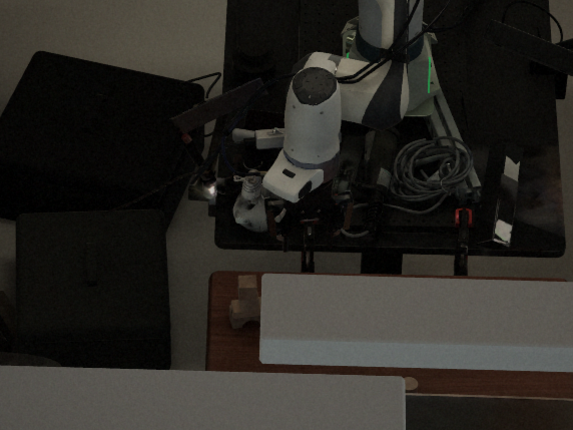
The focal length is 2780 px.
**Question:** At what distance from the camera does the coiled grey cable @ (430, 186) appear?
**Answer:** 4.77 meters.

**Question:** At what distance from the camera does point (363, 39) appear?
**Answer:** 4.82 meters.

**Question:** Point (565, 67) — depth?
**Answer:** 4.64 meters.

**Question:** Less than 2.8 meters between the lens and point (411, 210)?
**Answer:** No.

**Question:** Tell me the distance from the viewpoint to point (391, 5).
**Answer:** 4.30 meters.

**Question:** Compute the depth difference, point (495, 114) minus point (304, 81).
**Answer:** 0.73 meters.

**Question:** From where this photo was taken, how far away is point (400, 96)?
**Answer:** 4.31 meters.

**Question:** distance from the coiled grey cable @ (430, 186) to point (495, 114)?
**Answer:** 0.28 meters.

